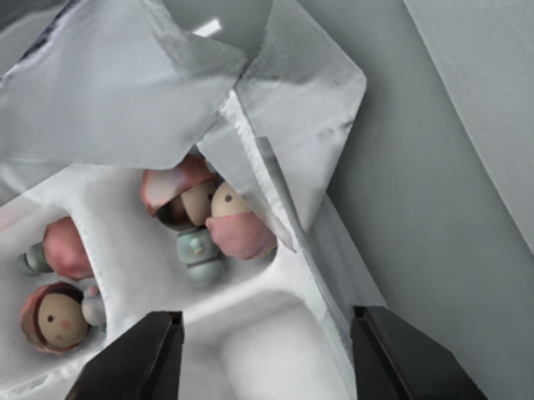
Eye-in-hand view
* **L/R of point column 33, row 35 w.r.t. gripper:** left
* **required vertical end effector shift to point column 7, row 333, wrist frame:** down by 0.053 m
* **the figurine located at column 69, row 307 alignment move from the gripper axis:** left by 0.054 m, then down by 0.044 m
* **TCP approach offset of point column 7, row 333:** 0.052 m
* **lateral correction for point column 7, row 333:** left by 0.072 m
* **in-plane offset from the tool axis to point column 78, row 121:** left by 0.043 m, then up by 0.009 m
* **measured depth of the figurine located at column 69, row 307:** 0.157 m
